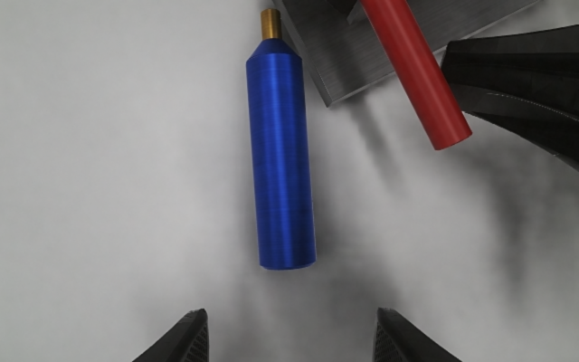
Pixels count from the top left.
Measured left/right from the fingertips, the spot at (366, 124) sits 1.8 inches to the right.
Measured left/right from the fingertips, the spot at (488, 97) sits 2.5 inches to the right.
Measured left/right from the fingertips, the spot at (17, 195) sits 5.1 inches to the left.
